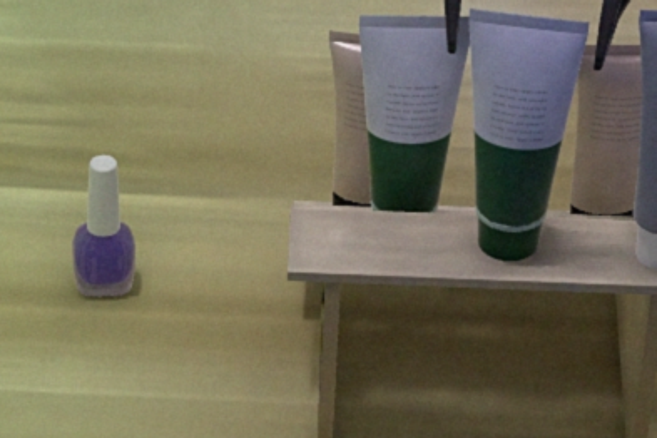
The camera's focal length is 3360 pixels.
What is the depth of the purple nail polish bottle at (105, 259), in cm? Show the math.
True size ≈ 3.3 cm
Opposite edges: (71, 259), (134, 259)
Size in the image = 134 − 71 = 63 px
Distance from the camera = focal length × true size / size in the image = 3360 × 3.3 / 63 = 176.0 cm
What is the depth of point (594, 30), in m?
1.915
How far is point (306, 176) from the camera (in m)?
1.818
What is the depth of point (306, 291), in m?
1.743
